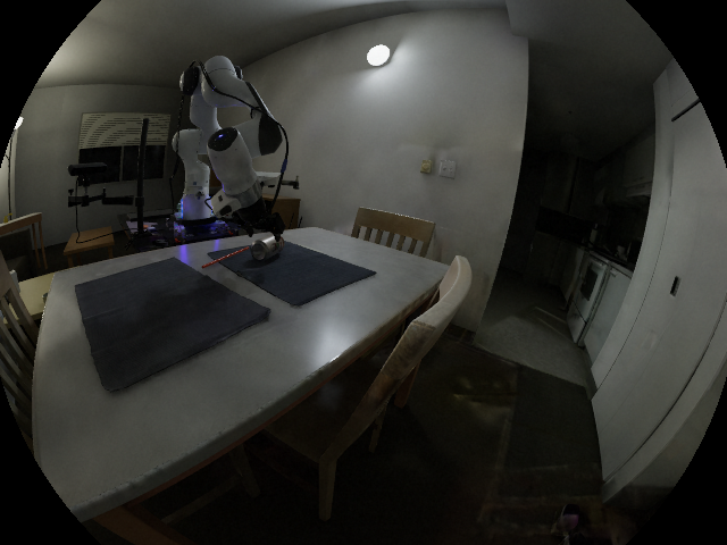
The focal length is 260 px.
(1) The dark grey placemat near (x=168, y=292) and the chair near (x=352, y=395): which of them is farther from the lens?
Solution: the chair
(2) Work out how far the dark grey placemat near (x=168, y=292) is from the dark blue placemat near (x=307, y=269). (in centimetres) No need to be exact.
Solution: approx. 37 cm
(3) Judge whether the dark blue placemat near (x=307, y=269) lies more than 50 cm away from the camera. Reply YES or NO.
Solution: YES
